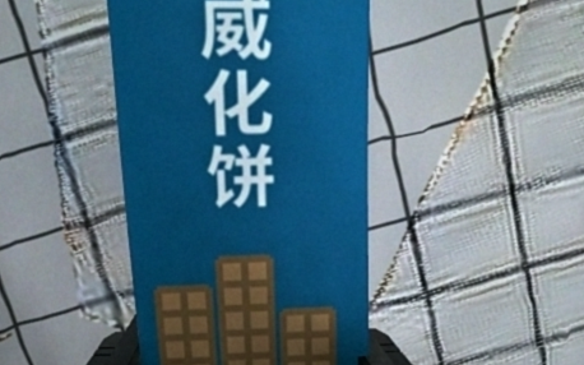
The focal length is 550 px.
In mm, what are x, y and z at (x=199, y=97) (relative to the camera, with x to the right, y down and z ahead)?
(-18, -17, 110)

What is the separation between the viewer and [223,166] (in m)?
0.112

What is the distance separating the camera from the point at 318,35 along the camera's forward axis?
0.370ft

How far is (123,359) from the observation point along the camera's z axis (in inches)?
4.62

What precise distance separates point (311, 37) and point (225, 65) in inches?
0.71

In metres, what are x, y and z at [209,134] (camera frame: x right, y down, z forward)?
(-0.017, -0.009, 0.111)

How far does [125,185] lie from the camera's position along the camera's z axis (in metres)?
0.110

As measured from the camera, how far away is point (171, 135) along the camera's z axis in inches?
4.34

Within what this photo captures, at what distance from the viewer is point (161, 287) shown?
114 mm

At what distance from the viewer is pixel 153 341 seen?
0.115 m

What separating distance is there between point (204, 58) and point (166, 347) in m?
0.061

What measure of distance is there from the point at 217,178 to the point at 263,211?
12 millimetres

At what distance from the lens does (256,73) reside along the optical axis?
0.366 ft

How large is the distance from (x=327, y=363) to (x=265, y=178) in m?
0.043

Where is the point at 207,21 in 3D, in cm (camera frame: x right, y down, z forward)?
(-1.7, -3.1, 10.9)

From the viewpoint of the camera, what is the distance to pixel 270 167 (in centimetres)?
11.4

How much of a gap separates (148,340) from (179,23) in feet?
0.213
